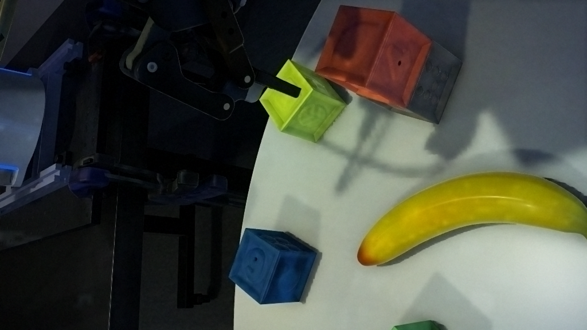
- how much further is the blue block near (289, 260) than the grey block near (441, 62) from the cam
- ~6.8 centimeters
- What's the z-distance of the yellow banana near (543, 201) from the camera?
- ~29.0 centimeters
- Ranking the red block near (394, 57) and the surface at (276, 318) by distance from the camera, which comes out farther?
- The surface at (276, 318)
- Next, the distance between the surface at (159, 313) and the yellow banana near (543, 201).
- ~194.5 centimeters
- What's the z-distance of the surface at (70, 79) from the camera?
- ~71.8 centimeters
